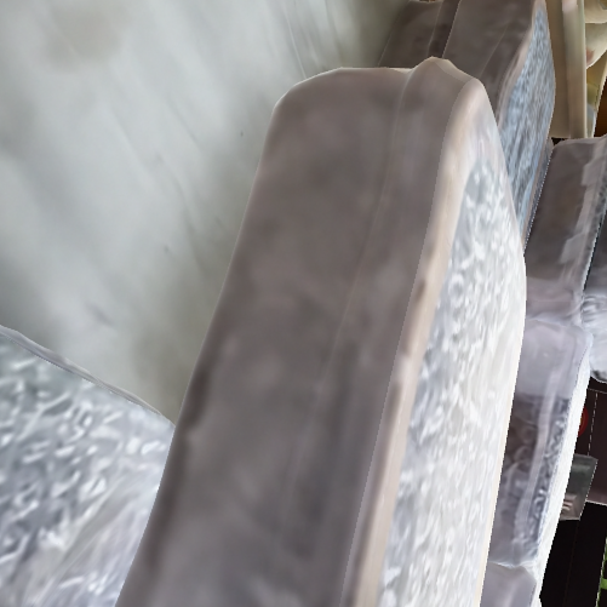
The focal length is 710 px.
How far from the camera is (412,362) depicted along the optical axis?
0.11 m

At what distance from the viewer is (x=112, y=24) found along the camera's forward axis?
0.21 metres

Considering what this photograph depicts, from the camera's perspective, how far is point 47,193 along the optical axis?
0.19 m

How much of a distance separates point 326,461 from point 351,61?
31.4 centimetres

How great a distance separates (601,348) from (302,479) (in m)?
0.38

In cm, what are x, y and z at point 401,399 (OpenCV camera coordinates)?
(1.5, 1.5, 10.8)

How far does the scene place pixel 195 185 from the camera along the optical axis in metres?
0.26

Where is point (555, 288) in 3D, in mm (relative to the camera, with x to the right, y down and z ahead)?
(143, -8, 412)

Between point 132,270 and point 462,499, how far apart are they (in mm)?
137

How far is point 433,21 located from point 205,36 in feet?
0.67

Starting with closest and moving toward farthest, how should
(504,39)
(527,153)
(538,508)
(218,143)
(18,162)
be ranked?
(18,162) < (218,143) < (538,508) < (504,39) < (527,153)

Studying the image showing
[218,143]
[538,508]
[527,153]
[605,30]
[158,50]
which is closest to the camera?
[158,50]

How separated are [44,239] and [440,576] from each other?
13.5cm

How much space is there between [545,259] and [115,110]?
29.2cm

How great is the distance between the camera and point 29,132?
18.7cm

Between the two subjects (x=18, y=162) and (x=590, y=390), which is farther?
(x=590, y=390)

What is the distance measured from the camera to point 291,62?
31.7cm

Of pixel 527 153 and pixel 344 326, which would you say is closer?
pixel 344 326

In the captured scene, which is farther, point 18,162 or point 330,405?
point 18,162

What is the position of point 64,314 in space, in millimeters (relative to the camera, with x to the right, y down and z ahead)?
(-70, 3, 205)

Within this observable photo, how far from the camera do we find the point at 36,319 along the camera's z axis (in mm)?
196

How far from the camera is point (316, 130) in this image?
0.13m

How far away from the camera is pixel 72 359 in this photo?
0.21m
